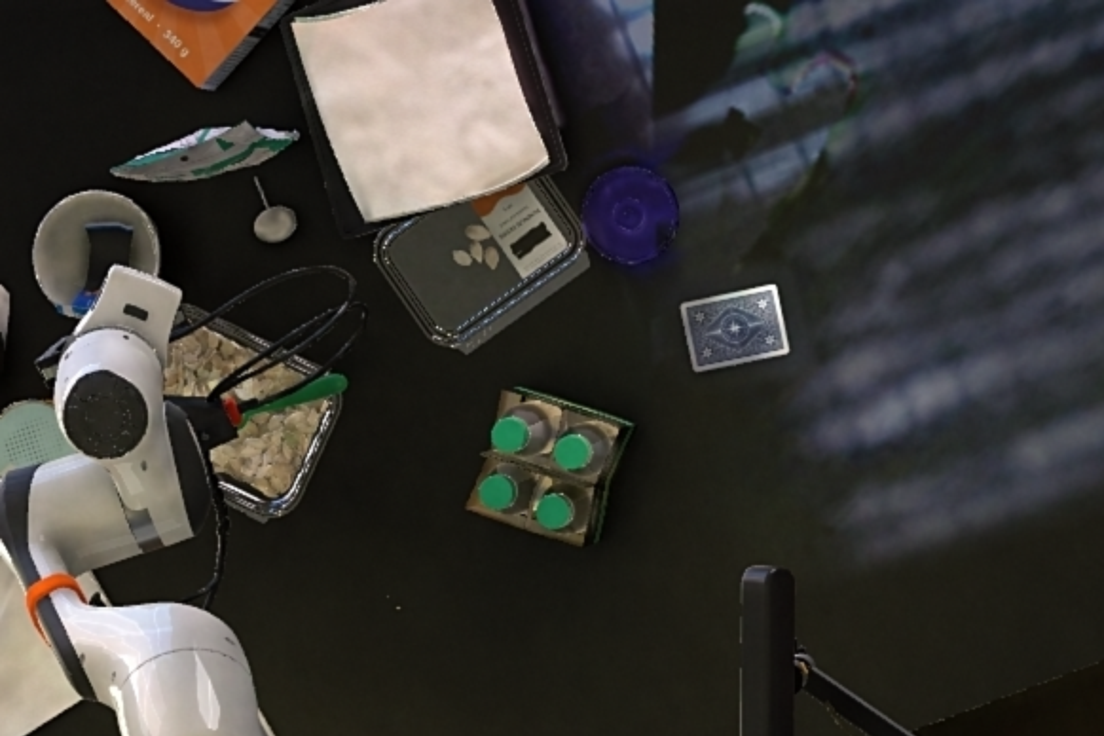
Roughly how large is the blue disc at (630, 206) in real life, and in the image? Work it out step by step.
Physical size ≈ 8.7 cm
Opposite edges: (630, 165), (630, 263)
Size in pixels = 263 - 165 = 98 px
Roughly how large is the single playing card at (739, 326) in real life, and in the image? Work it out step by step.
Physical size ≈ 8.8 cm
Opposite edges: (686, 338), (783, 318)
Size in pixels = √((783 - 686)² + (338 - 318)²) = 99 px
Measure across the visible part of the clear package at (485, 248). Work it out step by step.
Physical size ≈ 17.4 cm
Opposite edges: (405, 305), (563, 195)
Size in pixels = √((563 - 405)² + (305 - 195)²) = 193 px
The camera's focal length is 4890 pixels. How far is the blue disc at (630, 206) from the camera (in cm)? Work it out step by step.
Distance = focal length × physical size / size in pixels = 4890 × 8.7 / 98 = 434.1 cm
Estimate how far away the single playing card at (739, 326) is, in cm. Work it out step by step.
Distance = focal length × physical size / size in pixels = 4890 × 8.8 / 99 = 434.7 cm
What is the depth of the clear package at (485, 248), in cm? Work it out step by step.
Distance = focal length × physical size / size in pixels = 4890 × 17.4 / 193 = 440.9 cm
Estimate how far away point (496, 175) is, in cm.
427.0
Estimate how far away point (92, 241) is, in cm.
439.2
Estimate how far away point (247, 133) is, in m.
4.197
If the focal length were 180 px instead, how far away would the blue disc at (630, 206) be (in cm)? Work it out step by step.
Distance = focal length × physical size / size in pixels = 180 × 8.7 / 98 = 16.0 cm
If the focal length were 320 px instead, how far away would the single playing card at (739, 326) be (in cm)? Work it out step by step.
Distance = focal length × physical size / size in pixels = 320 × 8.8 / 99 = 28.4 cm
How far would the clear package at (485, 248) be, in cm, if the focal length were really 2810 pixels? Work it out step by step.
Distance = focal length × physical size / size in pixels = 2810 × 17.4 / 193 = 253.3 cm
